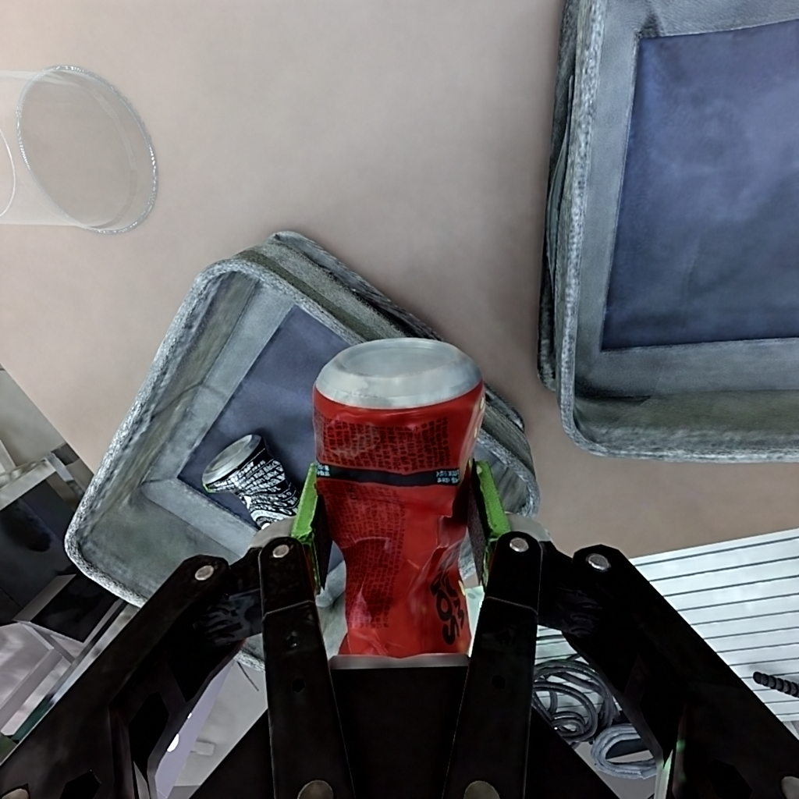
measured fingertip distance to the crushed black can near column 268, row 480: 192 millimeters
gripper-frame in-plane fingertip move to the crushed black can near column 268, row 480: 97 millimeters to the left, 100 millimeters down
